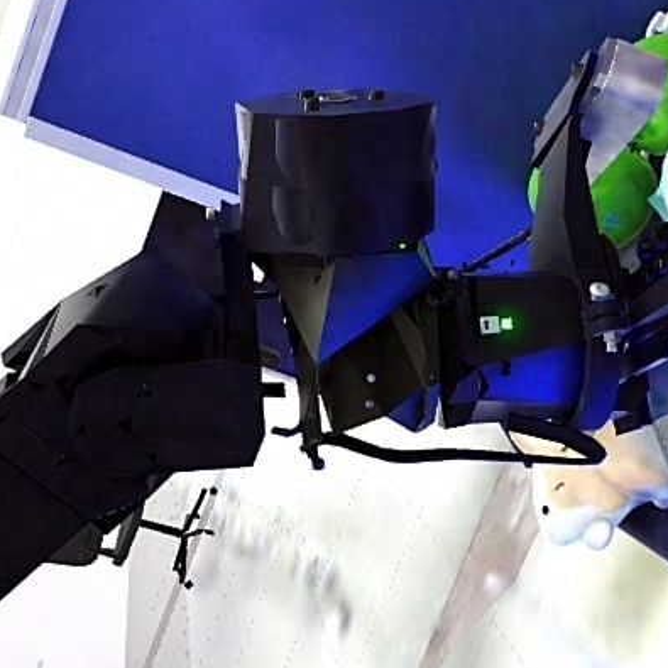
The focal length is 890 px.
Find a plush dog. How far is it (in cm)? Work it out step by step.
Pixel: (585, 518)
Opposite edges: (534, 506), (630, 509)
Apparent size = sqrt((630 - 534)^2 + (509 - 506)^2) = 96 px
Real size: about 10.5 cm
Depth = focal length * real size / apparent size = 890 * 10.5 / 96 = 97.3 cm
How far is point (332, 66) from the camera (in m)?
0.590
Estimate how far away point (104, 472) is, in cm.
26.7
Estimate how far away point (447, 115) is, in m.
0.615
